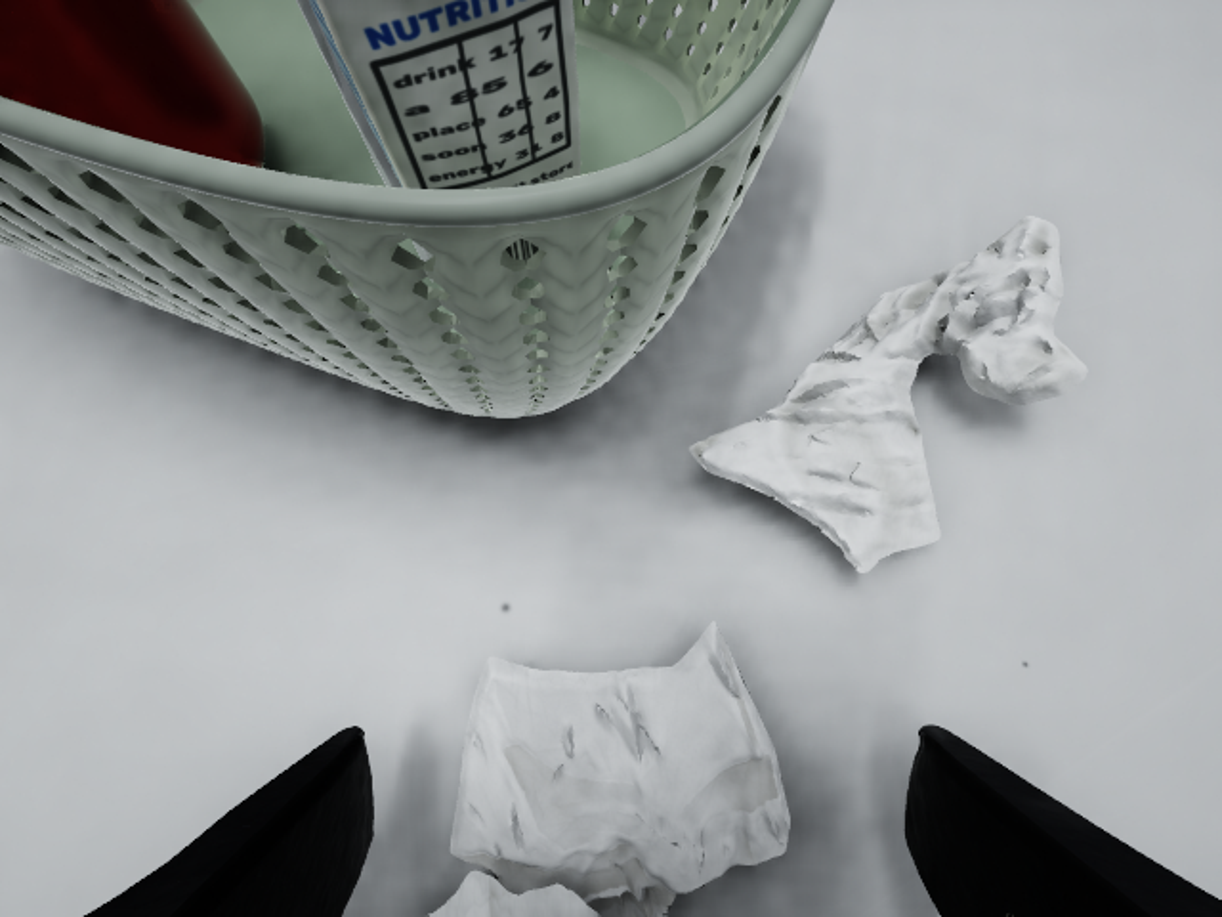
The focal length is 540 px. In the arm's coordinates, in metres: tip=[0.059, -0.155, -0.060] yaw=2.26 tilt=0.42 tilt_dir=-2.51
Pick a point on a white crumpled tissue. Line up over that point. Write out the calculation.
White crumpled tissue: at (701, 789)
Going straight down, the gripper lands at: (635, 763)
Gap right in the picture ≈ 0.013 m
Gap up in the picture ≈ -0.004 m
Picture right, in the arm's axes = (cos(yaw), sin(yaw)) = (cos(2.26), sin(2.26)) = (-0.636, 0.772)
Picture up, in the arm's axes = (-sin(yaw), cos(yaw)) = (-0.772, -0.636)
Move = gap right × picture right + gap up × picture up = 0.013 × (-0.636, 0.772) + (-0.004) × (-0.772, -0.636) = (-0.005, 0.013) m
Goal = tip + move = (0.059, -0.155) + (-0.005, 0.013) = (0.054, -0.142) m
Distance to move = √((-0.005)² + 0.013²) = 0.014 m
Lined up already (within 0.02 m)? 0.014 < 0.02, so yes
